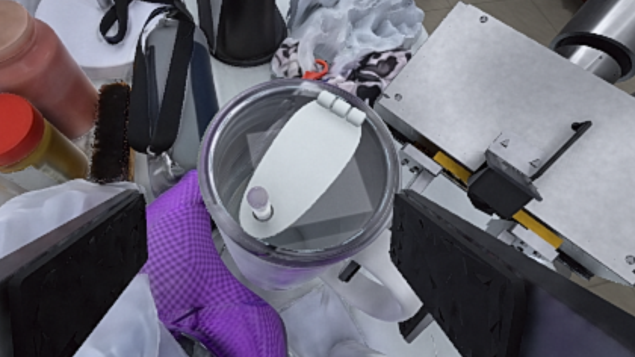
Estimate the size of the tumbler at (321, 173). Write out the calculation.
Actual span: about 9.9 cm
Edge pixels: (198, 173), (401, 173)
Span in pixels = 401 - 198 = 203 px
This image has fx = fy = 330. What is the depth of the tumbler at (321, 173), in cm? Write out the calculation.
Distance from the camera = focal length * actual span / span in pixels = 330 * 9.9 / 203 = 16.1 cm
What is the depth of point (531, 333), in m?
0.051
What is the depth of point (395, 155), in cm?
16.8
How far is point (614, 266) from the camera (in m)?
0.173
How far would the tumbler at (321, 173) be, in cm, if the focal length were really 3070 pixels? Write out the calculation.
Distance from the camera = focal length * actual span / span in pixels = 3070 * 9.9 / 203 = 149.7 cm
